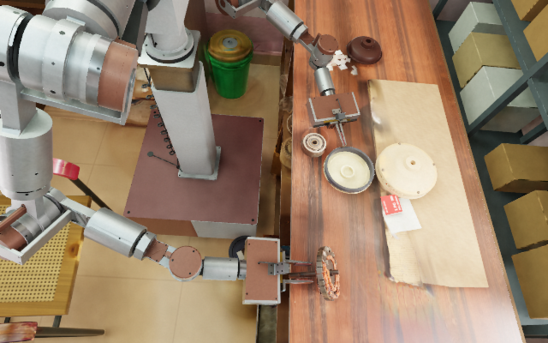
Operator: The brown fan cover at (371, 51) is how far from the camera?
Robot: Approximately 1216 millimetres
Operator: The green bin at (236, 75) is how far from the camera?
Robot: Approximately 1893 millimetres
Operator: The cream disc at (414, 165) is how far from the camera?
Robot: Approximately 948 millimetres
Operator: The open fan housing at (347, 162) is how far from the camera?
Robot: Approximately 1023 millimetres
Operator: The brown cardboard sheet at (396, 120) is how far from the camera?
Robot: Approximately 1118 millimetres
